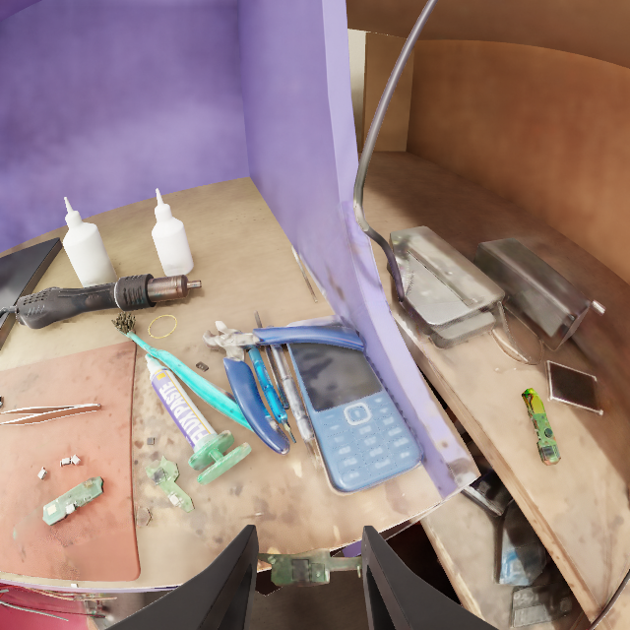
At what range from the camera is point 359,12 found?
363mm

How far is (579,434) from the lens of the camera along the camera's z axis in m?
0.171

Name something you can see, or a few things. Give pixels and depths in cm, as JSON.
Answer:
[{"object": "green circuit board", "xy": [57, 506], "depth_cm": 13.2}, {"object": "black hot air gun", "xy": [52, 298], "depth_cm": 24.3}, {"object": "blue feature phone", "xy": [375, 452], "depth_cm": 16.9}, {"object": "flux paste syringe", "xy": [166, 391], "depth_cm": 19.2}, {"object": "flat metal case", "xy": [428, 258], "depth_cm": 29.6}, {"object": "blue pliers", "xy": [278, 442], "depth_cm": 17.0}]

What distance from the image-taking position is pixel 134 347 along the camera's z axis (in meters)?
0.239

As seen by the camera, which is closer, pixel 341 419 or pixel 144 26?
pixel 341 419

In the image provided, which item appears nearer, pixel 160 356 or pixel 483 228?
pixel 160 356

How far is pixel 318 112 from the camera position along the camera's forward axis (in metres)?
0.189

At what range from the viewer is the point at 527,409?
0.193 m

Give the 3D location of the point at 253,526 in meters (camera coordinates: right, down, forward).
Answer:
(-0.022, 0.074, 0.093)

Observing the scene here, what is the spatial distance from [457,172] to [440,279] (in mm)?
526

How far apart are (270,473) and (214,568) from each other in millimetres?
113

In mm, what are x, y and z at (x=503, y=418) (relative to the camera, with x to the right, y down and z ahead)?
(134, 74, 190)

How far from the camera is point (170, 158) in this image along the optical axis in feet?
1.512

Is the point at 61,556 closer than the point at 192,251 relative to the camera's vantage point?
Yes

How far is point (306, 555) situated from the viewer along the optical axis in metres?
0.093

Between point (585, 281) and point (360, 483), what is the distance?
0.411 m

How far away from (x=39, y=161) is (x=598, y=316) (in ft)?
2.802

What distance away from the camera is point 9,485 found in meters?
0.134
